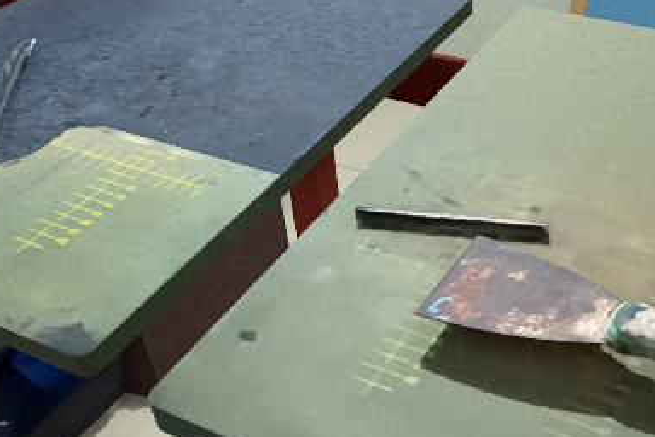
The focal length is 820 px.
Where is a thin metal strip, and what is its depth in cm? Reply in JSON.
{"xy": [391, 215], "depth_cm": 49.8}
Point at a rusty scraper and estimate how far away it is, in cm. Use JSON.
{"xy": [492, 273], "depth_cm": 43.0}
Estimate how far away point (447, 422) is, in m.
0.39
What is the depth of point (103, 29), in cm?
72.8
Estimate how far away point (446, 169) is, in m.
0.55
